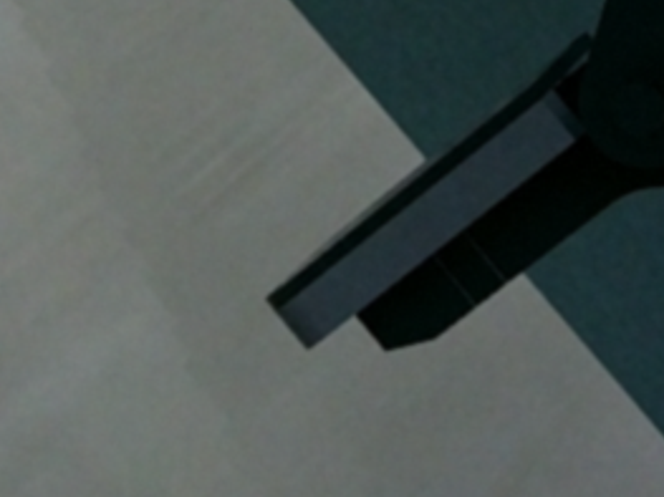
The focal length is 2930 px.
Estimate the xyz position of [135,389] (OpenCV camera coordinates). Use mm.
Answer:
(-38, 27, 558)

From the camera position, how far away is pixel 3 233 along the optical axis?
0.557 metres

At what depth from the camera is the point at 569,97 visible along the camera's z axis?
27.7 centimetres

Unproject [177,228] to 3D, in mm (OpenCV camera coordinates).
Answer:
(-31, -4, 587)

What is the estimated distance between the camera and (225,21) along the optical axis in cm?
62.7

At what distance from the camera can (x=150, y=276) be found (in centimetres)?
57.6

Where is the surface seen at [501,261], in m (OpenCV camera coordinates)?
(0.016, 0.001, 0.284)

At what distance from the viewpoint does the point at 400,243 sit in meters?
0.282

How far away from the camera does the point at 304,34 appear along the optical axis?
2.102 feet

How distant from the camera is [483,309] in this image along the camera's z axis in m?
0.632

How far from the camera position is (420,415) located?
1.979 ft

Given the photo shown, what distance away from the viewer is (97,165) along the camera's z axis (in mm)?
582
